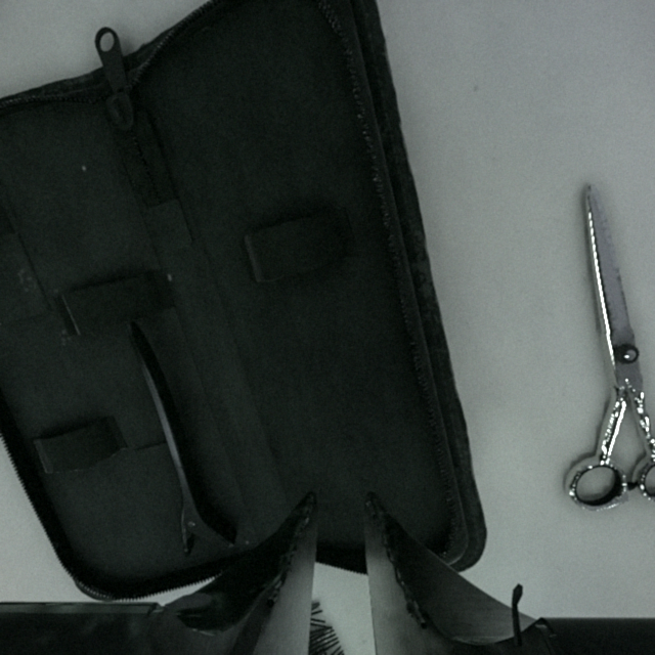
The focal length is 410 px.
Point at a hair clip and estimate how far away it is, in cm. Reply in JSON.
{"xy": [198, 504], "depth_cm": 18.5}
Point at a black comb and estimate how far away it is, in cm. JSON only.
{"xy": [313, 639], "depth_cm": 21.7}
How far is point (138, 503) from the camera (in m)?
0.196
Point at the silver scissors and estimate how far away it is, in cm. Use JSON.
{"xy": [611, 305], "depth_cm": 17.6}
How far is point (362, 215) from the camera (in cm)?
13.5
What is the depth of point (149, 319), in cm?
17.7
